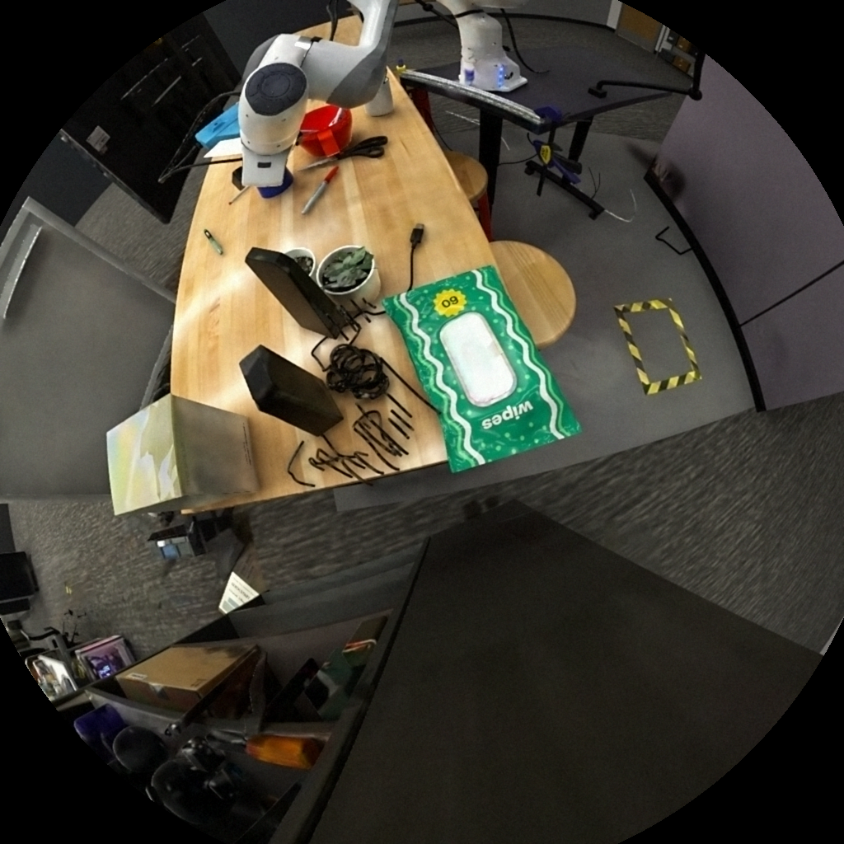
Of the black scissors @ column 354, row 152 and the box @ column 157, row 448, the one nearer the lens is the box.
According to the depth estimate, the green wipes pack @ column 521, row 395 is 13.5 in from the camera.
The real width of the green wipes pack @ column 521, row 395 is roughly 5.7 in.
